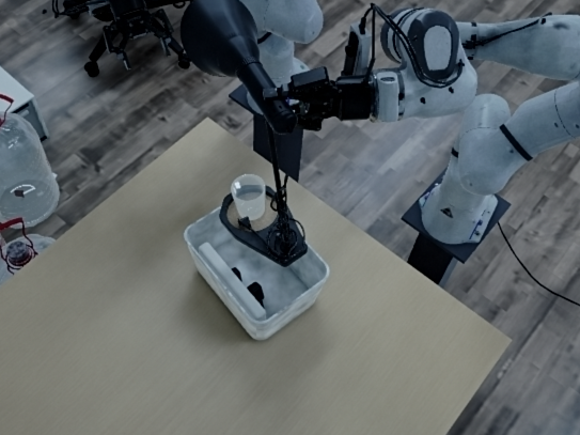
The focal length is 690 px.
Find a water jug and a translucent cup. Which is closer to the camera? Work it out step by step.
Water jug: pixel (3, 146), depth ≈ 229.4 cm
Translucent cup: pixel (248, 188), depth ≈ 154.3 cm
Compare the depths: 154.3 < 229.4
Closer to the camera: translucent cup
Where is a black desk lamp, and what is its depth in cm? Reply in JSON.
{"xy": [228, 37], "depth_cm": 118.6}
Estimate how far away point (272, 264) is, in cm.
174.0
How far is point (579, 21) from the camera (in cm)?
114.4
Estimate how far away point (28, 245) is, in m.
2.053
